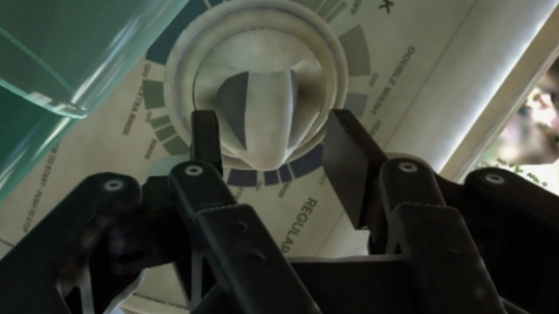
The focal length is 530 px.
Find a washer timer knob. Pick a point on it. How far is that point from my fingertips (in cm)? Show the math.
Where the fingertips would meet: at (267, 135), depth: about 17.2 cm
Washer timer knob: at (270, 51), depth: about 18.3 cm
Forward = object depth - fingertip depth = 18.3 - 17.2 = 1.1 cm
Right of the fingertips: about 0.2 cm
Down from the fingertips: about -2.9 cm
Total distance = sqrt(forward^2 + right^2 + down^2) = sqrt(1.1^2 + 0.2^2 + (-2.9)^2) = 3.1 cm
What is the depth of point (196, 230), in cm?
10.1
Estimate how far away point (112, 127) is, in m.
0.221
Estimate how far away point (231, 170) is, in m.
0.228
